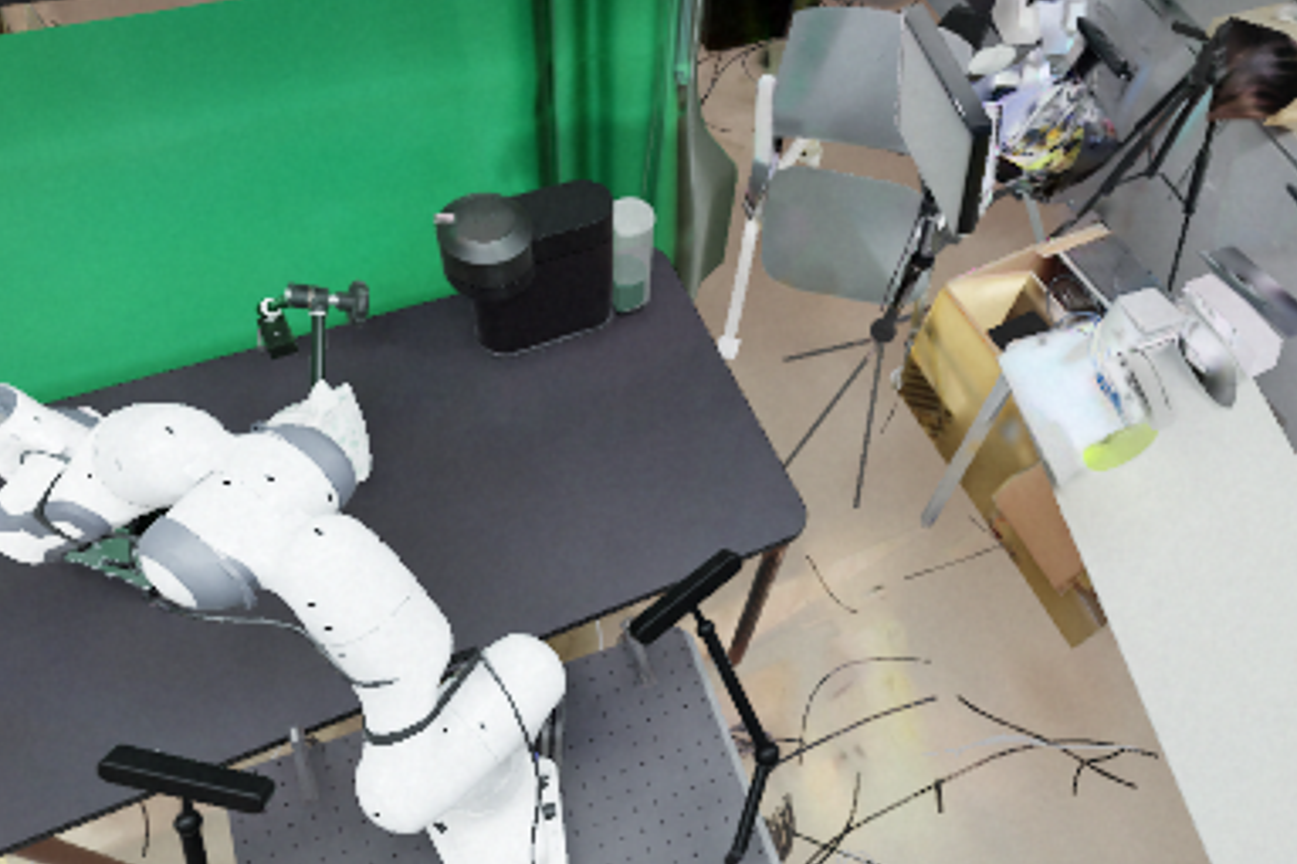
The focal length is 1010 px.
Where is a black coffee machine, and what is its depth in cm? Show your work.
Pixel: (540, 286)
Edges: (454, 289), (612, 236)
Apparent size = √((612 - 454)² + (289 - 236)²) = 167 px
Real size ≈ 27.2 cm
Distance from the camera = focal length × real size / apparent size = 1010 × 27.2 / 167 = 164.5 cm
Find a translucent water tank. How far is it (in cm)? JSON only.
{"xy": [638, 255], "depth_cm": 178.1}
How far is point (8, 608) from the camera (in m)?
1.486
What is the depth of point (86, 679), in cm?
145.6
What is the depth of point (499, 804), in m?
1.273
